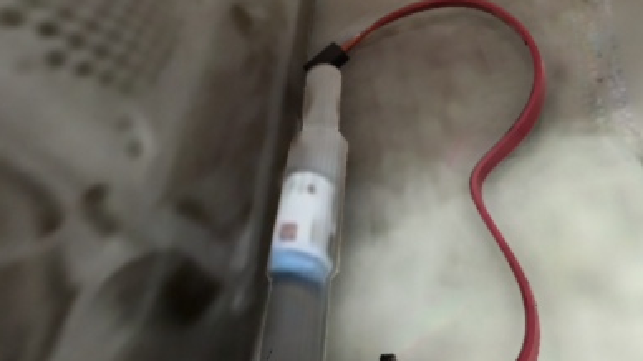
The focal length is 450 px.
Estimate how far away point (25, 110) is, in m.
0.101
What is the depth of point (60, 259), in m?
0.099
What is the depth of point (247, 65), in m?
0.197
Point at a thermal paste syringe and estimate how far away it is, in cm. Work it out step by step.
Location: (319, 202)
Endpoints: (270, 245), (339, 253)
Size in the image = √((339 − 270)² + (253 − 245)²) = 69 px
Real size ≈ 2.4 cm
Depth = focal length × real size / size in the image = 450 × 2.4 / 69 = 15.7 cm
